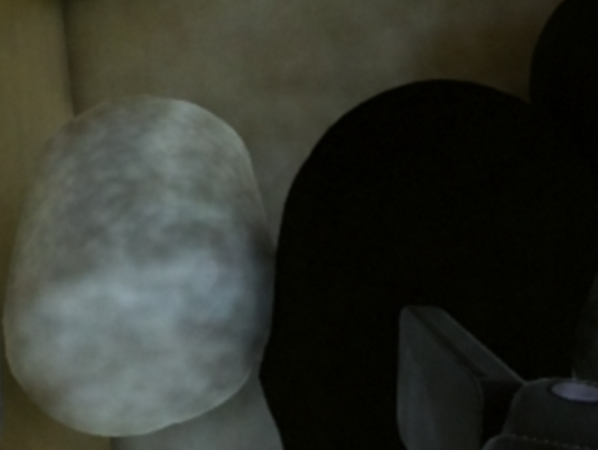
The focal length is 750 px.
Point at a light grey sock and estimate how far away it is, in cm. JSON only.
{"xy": [122, 315], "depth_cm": 16.8}
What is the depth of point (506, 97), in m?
0.165
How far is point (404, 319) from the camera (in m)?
0.118
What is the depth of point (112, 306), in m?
0.169
